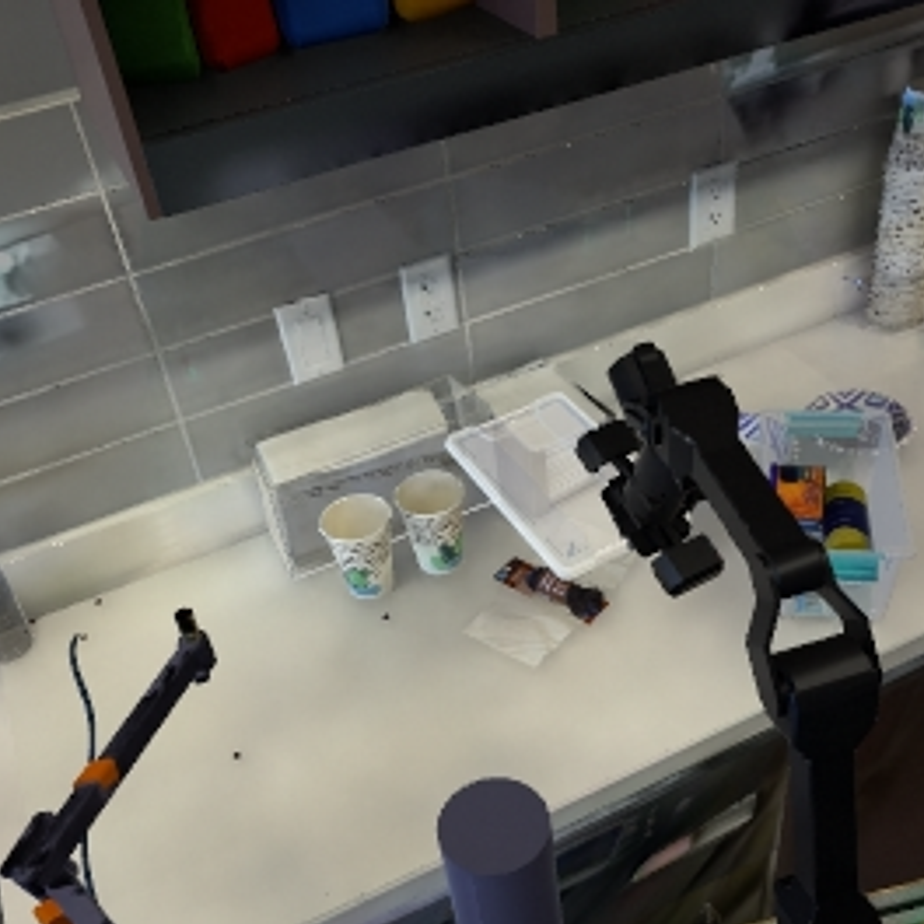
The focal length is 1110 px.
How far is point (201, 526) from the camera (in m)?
1.487
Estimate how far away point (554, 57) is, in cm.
98.6
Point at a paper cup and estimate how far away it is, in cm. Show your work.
Location: (428, 505)
Opposite edges: (430, 469), (430, 573)
Span in pixels = 573 - 469 = 104 px
Real span ≈ 13.3 cm
Distance from the camera = focal length * real span / span in pixels = 1110 * 13.3 / 104 = 142.0 cm
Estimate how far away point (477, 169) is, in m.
1.387
